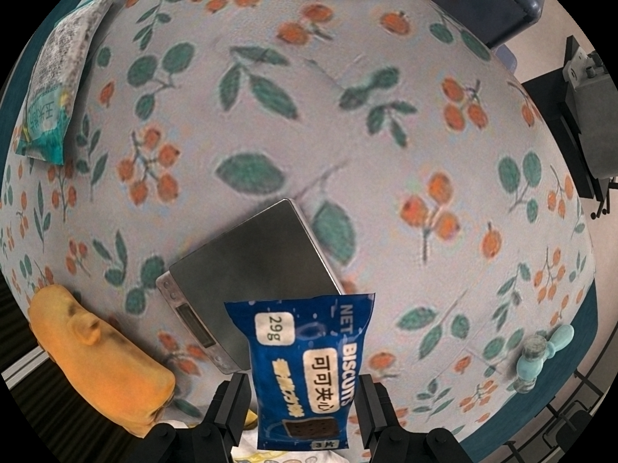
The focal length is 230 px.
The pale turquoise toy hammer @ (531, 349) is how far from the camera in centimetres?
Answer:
15.5 cm
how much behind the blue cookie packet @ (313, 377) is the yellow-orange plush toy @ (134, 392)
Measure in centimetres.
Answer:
3.8 cm
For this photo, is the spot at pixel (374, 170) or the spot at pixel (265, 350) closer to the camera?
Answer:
the spot at pixel (265, 350)
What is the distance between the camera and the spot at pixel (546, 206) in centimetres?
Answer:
14.7 cm
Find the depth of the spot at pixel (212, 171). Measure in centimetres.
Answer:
14.5 cm
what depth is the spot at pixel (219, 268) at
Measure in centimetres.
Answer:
14.0 cm
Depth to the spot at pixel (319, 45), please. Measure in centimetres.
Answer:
12.9 cm
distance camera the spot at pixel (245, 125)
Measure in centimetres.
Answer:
14.0 cm
